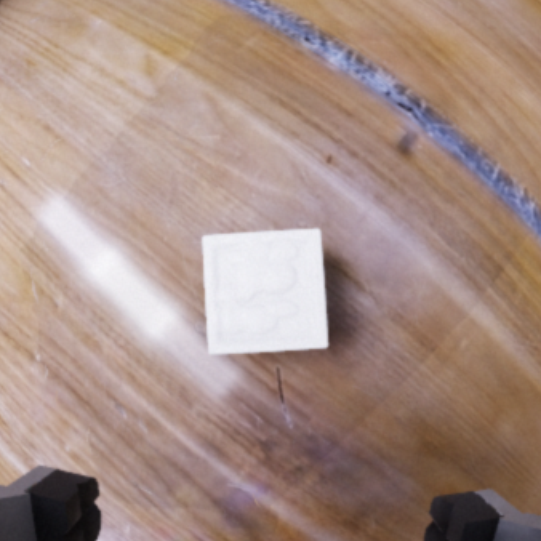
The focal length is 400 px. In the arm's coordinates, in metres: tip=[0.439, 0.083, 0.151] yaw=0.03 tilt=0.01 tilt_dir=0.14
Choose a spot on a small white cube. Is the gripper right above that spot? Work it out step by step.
Small white cube: at (276, 311)
Going straight down, the gripper lands at: (265, 393)
Error right in the image ≈ 0.002 m
Error up in the image ≈ 0.048 m
Image right, in the arm's axes = (cos(yaw), sin(yaw)) = (cos(0.03), sin(0.03)) = (1.000, 0.030)
Image up, in the arm's axes = (-sin(yaw), cos(yaw)) = (-0.030, 1.000)
Move = error right × image right + error up × image up = 0.002 × (1.000, 0.030) + 0.048 × (-0.030, 1.000) = (0.001, 0.048) m
New position = tip + move = (0.439, 0.083) + (0.001, 0.048) = (0.440, 0.131) m
Length of the move = √(0.001² + 0.048²) = 0.048 m
Lined up (within 0.02 m)? 0.048 ≥ 0.02, so no
